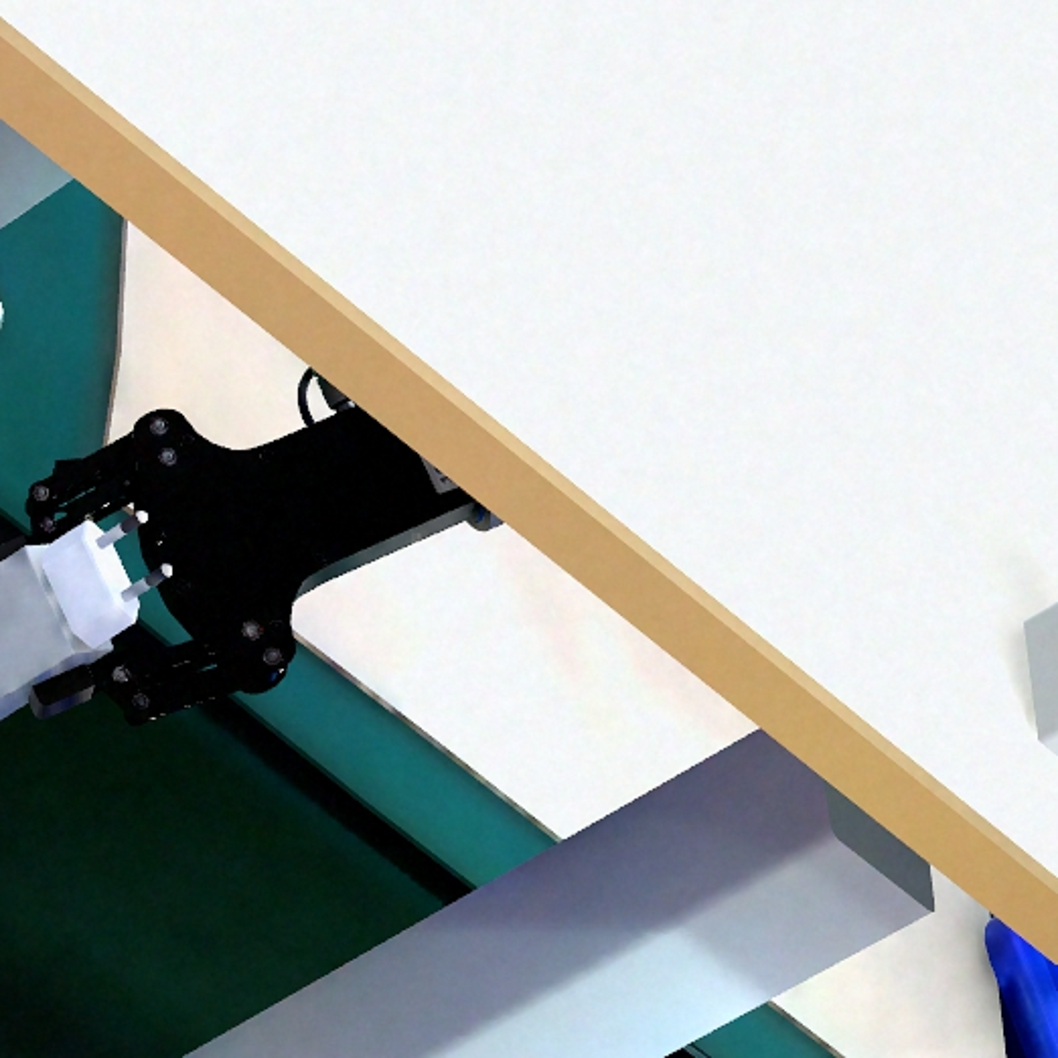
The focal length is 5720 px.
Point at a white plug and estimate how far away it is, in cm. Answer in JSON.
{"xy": [47, 594], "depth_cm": 172.6}
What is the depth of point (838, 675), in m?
1.176
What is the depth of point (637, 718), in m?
2.102
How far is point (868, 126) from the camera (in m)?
1.333
